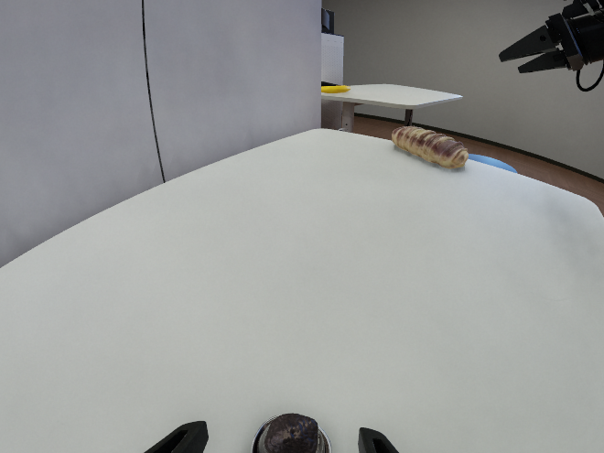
**Question:** I wonder if the spot at (345, 155) is further away from the camera than the dark brown coffee capsule @ (282, 437). Reply YES or NO.
**Answer:** YES

**Question:** Where along the depth axis is the spot at (542, 356), counting from the camera? Roughly is fine.
**Answer:** 14 cm

**Question:** Which one is less deep in the scene, the spot at (472, 188) or the spot at (195, 247)?
**Answer:** the spot at (195, 247)

**Question:** What's the range from the camera to the spot at (297, 327)? Roughly is fine.
**Answer:** 18 cm

**Question:** The spot at (597, 268) or the spot at (57, 380): which one is farther away from the camera?
**Answer:** the spot at (597, 268)

**Question:** For the log: distance between the spot at (195, 247) and the dark brown coffee capsule @ (282, 437)? Roughly is fine.
**Answer:** 20 cm

**Question:** How far off is the spot at (597, 268) from the spot at (345, 155)? Roughly is fine.
**Answer:** 40 cm

